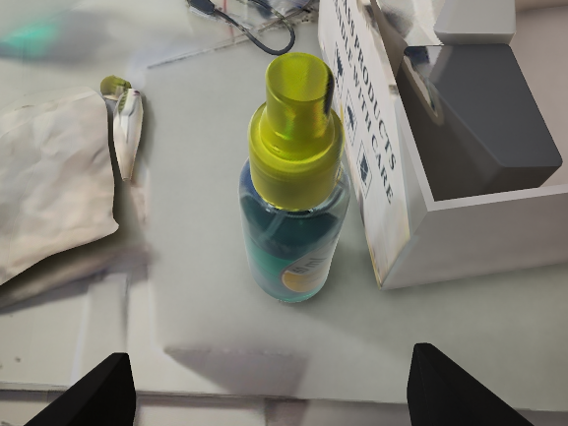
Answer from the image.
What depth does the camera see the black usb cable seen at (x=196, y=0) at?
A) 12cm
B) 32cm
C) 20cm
B
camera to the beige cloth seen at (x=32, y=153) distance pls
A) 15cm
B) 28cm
B
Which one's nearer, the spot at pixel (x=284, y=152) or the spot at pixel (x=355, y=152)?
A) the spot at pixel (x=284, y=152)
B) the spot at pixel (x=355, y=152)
A
